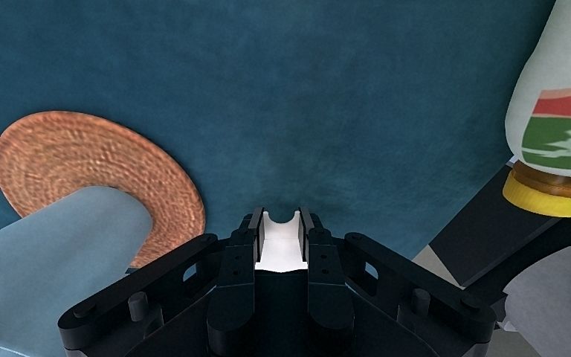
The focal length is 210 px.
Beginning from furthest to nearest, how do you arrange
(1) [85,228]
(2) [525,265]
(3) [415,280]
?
(2) [525,265] > (1) [85,228] > (3) [415,280]

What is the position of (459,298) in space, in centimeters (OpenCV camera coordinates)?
(5.7, 3.9, 6.8)

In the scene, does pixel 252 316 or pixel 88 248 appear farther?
pixel 88 248

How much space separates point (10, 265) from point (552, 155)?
276 mm

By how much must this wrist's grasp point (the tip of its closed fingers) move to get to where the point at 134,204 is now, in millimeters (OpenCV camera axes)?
(-115, -12, 11)

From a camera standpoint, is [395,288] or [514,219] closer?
[395,288]

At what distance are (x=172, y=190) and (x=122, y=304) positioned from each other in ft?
0.357

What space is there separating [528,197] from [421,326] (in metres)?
0.140

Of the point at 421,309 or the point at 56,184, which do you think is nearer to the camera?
the point at 421,309

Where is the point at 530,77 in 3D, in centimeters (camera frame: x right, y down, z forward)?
(13.3, -5.5, 11.3)

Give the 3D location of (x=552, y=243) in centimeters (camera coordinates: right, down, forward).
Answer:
(25.7, 6.3, 20.1)

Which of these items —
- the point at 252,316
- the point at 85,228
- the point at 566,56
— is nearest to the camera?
the point at 252,316

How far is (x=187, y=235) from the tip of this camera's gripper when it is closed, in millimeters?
97

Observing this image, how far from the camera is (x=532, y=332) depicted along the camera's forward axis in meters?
0.211

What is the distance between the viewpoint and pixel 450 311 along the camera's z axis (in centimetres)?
6.5

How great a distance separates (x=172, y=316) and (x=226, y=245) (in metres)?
0.036

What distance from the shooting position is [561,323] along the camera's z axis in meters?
0.183

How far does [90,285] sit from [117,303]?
7.6 centimetres

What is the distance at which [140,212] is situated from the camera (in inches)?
6.45

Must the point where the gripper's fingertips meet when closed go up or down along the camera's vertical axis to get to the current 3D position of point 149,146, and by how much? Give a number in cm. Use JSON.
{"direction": "up", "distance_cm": 5.5}

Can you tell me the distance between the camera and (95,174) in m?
0.157

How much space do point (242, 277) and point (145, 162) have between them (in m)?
0.128

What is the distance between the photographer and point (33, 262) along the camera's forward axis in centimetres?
10.0

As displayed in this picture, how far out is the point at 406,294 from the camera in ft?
0.256

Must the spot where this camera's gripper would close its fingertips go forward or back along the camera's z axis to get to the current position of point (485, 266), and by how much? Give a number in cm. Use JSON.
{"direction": "forward", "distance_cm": 8.6}

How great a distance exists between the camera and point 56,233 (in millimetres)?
115

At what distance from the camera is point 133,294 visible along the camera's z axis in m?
0.069
